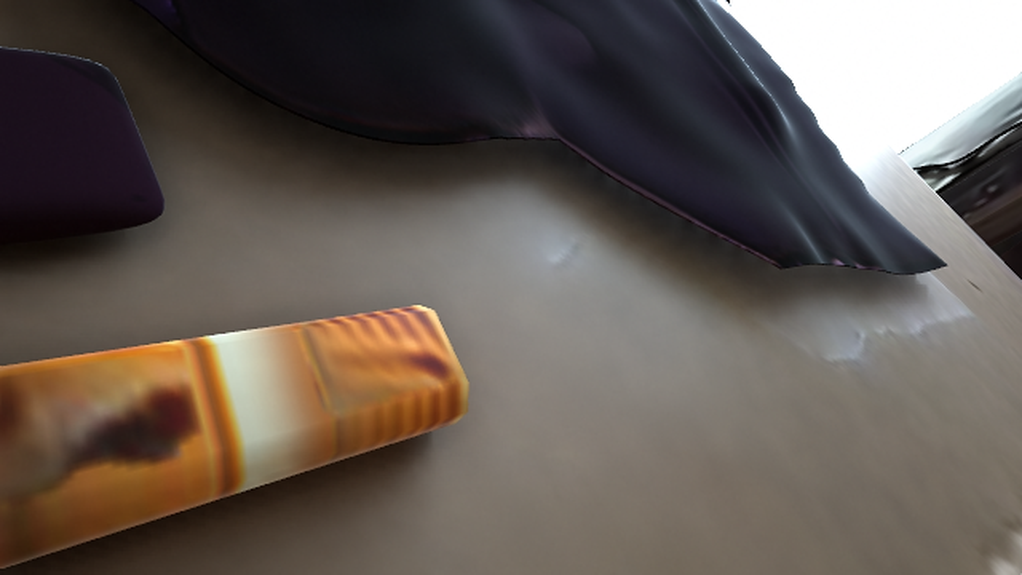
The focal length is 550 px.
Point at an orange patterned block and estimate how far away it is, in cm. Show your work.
Location: (222, 416)
Edge pixels: (191, 338), (240, 491)
Size in the image = sqrt((240 - 191)^2 + (491 - 338)^2) = 161 px
Real size ≈ 3.6 cm
Distance = focal length * real size / size in the image = 550 * 3.6 / 161 = 12.3 cm
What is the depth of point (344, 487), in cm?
14.2
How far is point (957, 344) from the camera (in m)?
0.44
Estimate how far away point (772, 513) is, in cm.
21.5
